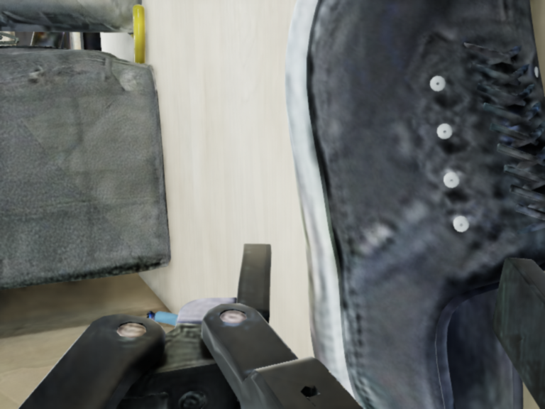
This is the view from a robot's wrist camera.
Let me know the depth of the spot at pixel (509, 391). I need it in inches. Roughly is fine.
10 in.

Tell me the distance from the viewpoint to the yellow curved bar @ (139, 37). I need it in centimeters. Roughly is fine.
70 cm.

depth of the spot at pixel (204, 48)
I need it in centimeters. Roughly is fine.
55 cm.

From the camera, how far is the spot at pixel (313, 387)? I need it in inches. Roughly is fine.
4 in.

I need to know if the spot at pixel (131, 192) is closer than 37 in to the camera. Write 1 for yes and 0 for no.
1

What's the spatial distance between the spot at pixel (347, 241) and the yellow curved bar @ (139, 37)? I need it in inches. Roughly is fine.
21 in.

